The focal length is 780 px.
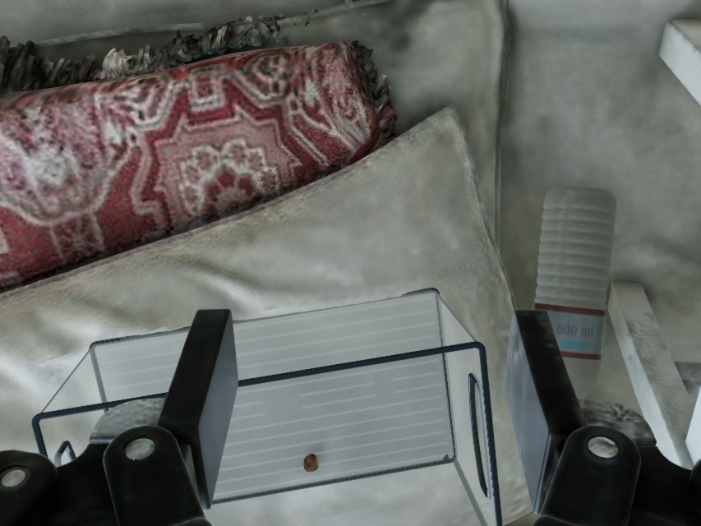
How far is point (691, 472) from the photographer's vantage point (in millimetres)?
123

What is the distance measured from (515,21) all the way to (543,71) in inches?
1.88

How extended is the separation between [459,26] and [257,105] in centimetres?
16.1

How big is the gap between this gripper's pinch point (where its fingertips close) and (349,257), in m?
0.372

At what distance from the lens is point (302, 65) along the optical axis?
56.5 centimetres

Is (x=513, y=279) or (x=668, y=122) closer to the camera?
(x=668, y=122)

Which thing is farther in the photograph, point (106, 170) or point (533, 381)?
point (106, 170)

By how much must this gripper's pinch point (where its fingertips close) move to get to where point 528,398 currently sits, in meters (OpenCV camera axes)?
(0.029, 0.010, -0.026)

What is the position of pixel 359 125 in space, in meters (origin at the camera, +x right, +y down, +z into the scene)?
(0.007, -0.099, 0.566)

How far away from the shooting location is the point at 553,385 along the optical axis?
141 mm

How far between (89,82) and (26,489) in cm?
51.9

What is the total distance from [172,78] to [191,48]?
41 mm

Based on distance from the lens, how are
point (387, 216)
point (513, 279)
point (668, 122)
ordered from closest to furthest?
point (387, 216)
point (668, 122)
point (513, 279)

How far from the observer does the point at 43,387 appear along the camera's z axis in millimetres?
556

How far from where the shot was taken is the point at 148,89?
565 mm

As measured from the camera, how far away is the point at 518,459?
0.630 meters

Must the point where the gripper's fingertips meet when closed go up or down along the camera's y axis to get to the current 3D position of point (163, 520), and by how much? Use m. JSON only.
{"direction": "down", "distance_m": 0.021}

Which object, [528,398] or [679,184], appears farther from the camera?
[679,184]

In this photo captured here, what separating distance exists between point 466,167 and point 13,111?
0.327 metres

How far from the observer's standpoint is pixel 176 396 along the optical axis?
0.459 ft

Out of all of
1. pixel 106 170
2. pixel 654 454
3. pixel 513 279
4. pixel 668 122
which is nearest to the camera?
pixel 654 454

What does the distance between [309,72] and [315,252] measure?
13.1cm

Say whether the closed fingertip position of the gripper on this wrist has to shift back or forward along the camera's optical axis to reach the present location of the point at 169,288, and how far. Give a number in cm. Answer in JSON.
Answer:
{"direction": "forward", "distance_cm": 38.0}

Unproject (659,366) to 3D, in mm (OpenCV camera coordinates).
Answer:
(239, 80, 603)

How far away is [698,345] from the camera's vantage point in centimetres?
73.8

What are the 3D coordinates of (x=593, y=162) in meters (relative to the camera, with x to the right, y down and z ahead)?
(0.204, -0.084, 0.652)

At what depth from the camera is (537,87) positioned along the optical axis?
0.632 metres
